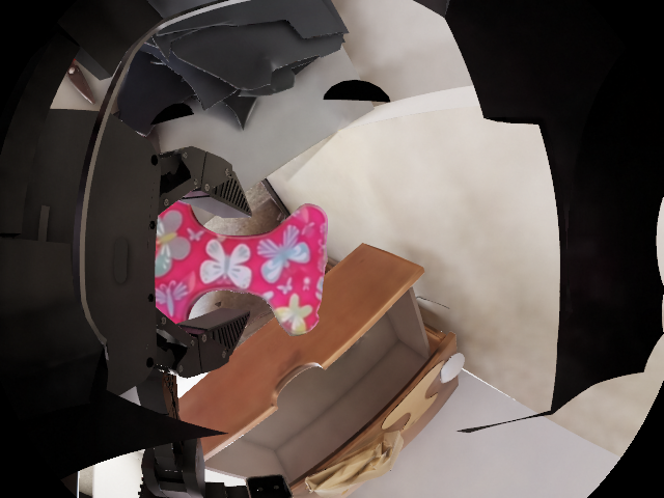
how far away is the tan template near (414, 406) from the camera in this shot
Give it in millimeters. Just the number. 482
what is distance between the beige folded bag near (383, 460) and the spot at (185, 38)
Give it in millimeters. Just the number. 764
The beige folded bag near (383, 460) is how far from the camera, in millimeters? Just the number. 391
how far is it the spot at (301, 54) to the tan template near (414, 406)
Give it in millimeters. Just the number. 701
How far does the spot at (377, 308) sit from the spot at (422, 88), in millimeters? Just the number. 380
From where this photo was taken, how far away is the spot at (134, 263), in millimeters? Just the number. 58
